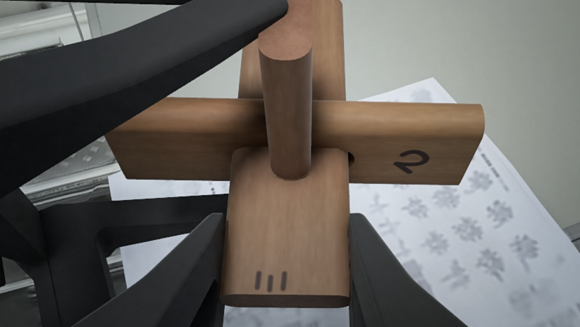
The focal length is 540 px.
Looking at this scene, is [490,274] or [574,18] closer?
[490,274]

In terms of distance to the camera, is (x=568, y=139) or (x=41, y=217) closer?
(x=41, y=217)

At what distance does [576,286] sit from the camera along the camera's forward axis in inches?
13.22

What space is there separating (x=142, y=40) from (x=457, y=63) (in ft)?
1.336

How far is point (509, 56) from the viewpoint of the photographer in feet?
1.492

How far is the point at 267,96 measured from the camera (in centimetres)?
10.3

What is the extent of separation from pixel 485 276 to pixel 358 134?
0.256m

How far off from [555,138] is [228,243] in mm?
359

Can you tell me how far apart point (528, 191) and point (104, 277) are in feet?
1.010

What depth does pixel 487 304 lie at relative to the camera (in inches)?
13.11

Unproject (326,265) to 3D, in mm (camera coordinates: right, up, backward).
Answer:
(8, -22, -116)

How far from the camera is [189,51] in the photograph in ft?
0.285

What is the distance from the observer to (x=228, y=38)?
0.091 metres

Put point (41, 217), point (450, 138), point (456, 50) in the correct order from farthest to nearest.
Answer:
point (456, 50)
point (41, 217)
point (450, 138)

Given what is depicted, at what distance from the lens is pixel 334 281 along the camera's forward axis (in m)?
0.114

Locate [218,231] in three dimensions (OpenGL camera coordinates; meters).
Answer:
(-0.015, -0.014, -0.114)

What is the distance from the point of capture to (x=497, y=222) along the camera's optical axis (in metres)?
0.365
